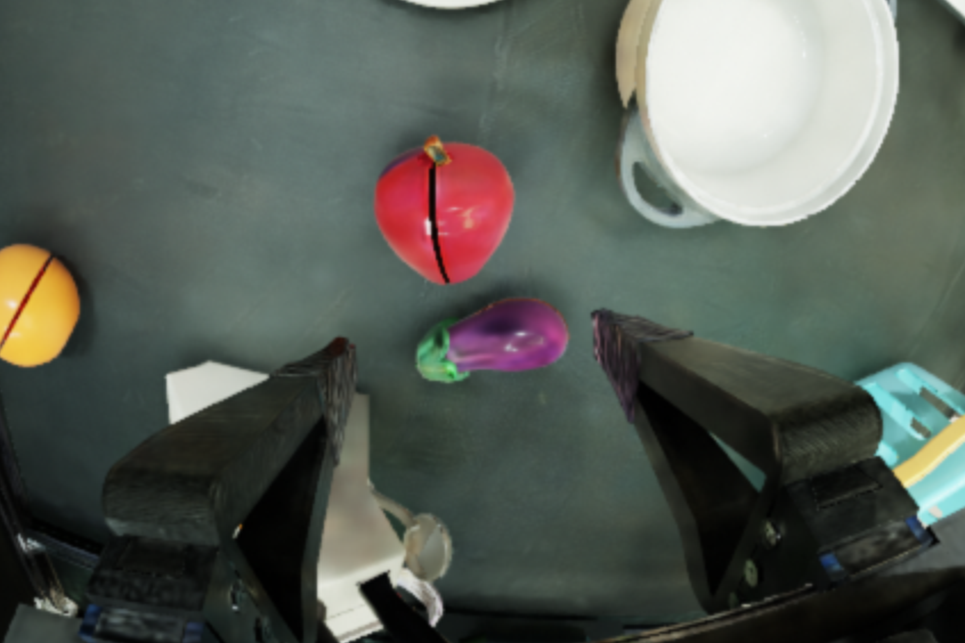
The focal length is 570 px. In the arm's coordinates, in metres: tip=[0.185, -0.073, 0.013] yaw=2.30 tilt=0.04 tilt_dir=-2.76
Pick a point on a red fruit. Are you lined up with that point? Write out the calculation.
Red fruit: at (477, 217)
Spot straight below the gripper: (459, 242)
Offset right in the picture ≈ 0.007 m
Offset up in the picture ≈ 0.007 m
Picture right, in the arm's axes = (cos(yaw), sin(yaw)) = (cos(2.30), sin(2.30)) = (-0.666, 0.746)
Picture up, in the arm's axes = (-sin(yaw), cos(yaw)) = (-0.746, -0.666)
Move = offset right * picture right + offset up * picture up = 0.007 * (-0.666, 0.746) + 0.007 * (-0.746, -0.666) = (-0.010, 0.001) m
Goal = tip + move = (0.185, -0.073) + (-0.010, 0.001) = (0.175, -0.072) m
Distance to move = sqrt((-0.010)^2 + 0.001^2) = 0.010 m
Lined up (within 0.02 m)? 0.010 < 0.02, so yes
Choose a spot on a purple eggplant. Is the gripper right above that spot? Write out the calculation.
Purple eggplant: at (450, 343)
Spot straight below the gripper: (459, 242)
Offset right in the picture ≈ -0.008 m
Offset up in the picture ≈ -0.063 m
Picture right, in the arm's axes = (cos(yaw), sin(yaw)) = (cos(2.30), sin(2.30)) = (-0.666, 0.746)
Picture up, in the arm's axes = (-sin(yaw), cos(yaw)) = (-0.746, -0.666)
Move = offset right * picture right + offset up * picture up = -0.008 * (-0.666, 0.746) + (-0.063) * (-0.746, -0.666) = (0.052, 0.036) m
Goal = tip + move = (0.185, -0.073) + (0.052, 0.036) = (0.237, -0.037) m
Distance to move = sqrt(0.052^2 + 0.036^2) = 0.063 m
Lined up (within 0.02 m)? 0.063 >= 0.02, so no
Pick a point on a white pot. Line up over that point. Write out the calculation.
White pot: at (722, 128)
Spot straight below the gripper: (459, 242)
Offset right in the picture ≈ 0.124 m
Offset up in the picture ≈ 0.022 m
Picture right, in the arm's axes = (cos(yaw), sin(yaw)) = (cos(2.30), sin(2.30)) = (-0.666, 0.746)
Picture up, in the arm's axes = (-sin(yaw), cos(yaw)) = (-0.746, -0.666)
Move = offset right * picture right + offset up * picture up = 0.124 * (-0.666, 0.746) + 0.022 * (-0.746, -0.666) = (-0.099, 0.078) m
Goal = tip + move = (0.185, -0.073) + (-0.099, 0.078) = (0.086, 0.005) m
Distance to move = sqrt((-0.099)^2 + 0.078^2) = 0.126 m
Already lined up (within 0.02 m)? 0.126 >= 0.02, so no
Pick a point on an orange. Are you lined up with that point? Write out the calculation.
Orange: at (55, 288)
Spot straight below the gripper: (459, 242)
Offset right in the picture ≈ -0.191 m
Offset up in the picture ≈ -0.011 m
Picture right, in the arm's axes = (cos(yaw), sin(yaw)) = (cos(2.30), sin(2.30)) = (-0.666, 0.746)
Picture up, in the arm's axes = (-sin(yaw), cos(yaw)) = (-0.746, -0.666)
Move = offset right * picture right + offset up * picture up = -0.191 * (-0.666, 0.746) + (-0.011) * (-0.746, -0.666) = (0.135, -0.135) m
Goal = tip + move = (0.185, -0.073) + (0.135, -0.135) = (0.320, -0.208) m
Distance to move = sqrt(0.135^2 + (-0.135)^2) = 0.191 m
Lined up (within 0.02 m)? 0.191 >= 0.02, so no
